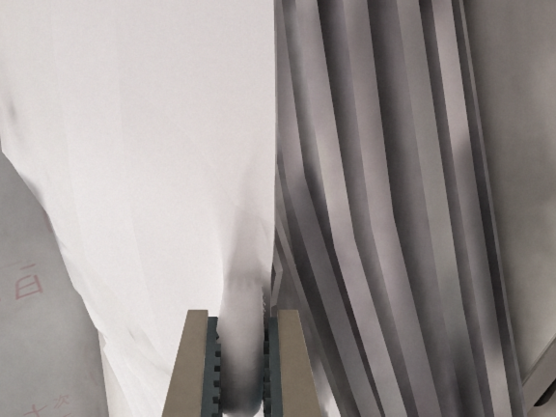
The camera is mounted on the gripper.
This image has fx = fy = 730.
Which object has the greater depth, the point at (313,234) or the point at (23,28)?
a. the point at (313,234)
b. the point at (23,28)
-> b
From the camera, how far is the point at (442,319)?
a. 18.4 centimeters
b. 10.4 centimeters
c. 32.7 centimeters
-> a
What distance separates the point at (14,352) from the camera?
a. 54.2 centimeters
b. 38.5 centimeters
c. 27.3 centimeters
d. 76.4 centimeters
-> d
